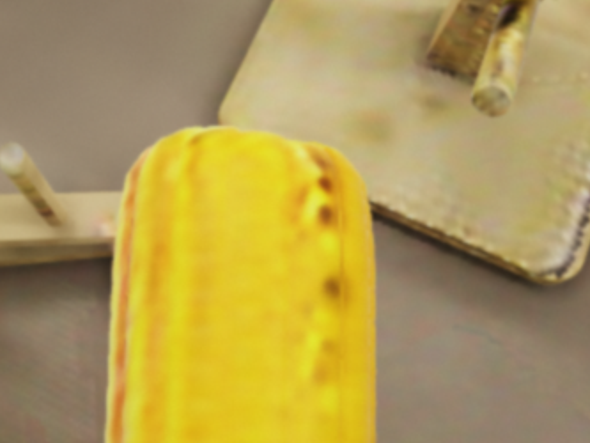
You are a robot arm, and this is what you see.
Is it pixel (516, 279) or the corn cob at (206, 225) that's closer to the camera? The corn cob at (206, 225).
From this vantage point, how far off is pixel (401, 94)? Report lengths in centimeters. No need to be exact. Approximately 38 cm.
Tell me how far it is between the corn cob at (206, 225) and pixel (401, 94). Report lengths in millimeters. Approximately 241 mm.
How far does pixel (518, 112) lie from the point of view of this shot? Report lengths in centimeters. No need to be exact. Approximately 38 cm.
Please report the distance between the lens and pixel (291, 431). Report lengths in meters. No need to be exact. Approximately 0.15 m.
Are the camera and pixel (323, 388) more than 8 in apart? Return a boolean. False
